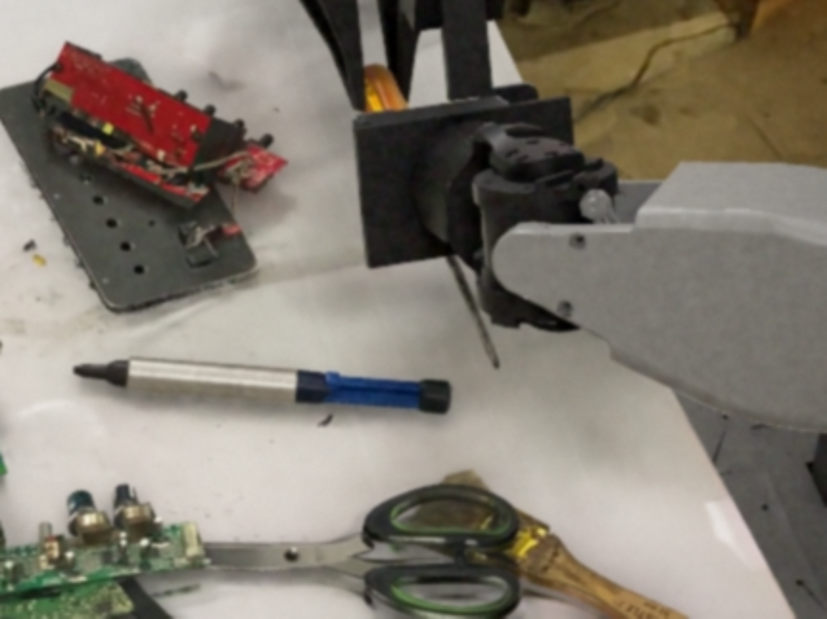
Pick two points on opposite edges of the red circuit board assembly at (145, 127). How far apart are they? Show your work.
Real size ≈ 5.1 cm
Endpoints: (121, 175), (164, 91)
Apparent size = √((164 − 121)² + (175 − 91)²) = 94 px
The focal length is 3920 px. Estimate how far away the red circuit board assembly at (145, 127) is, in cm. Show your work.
Distance from the camera = focal length × real size / apparent size = 3920 × 5.1 / 94 = 212.7 cm
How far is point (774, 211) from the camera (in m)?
1.599
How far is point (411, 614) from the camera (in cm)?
184.8
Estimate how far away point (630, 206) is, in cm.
169.5
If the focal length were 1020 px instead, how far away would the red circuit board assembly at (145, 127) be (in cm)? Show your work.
Distance from the camera = focal length × real size / apparent size = 1020 × 5.1 / 94 = 55.3 cm
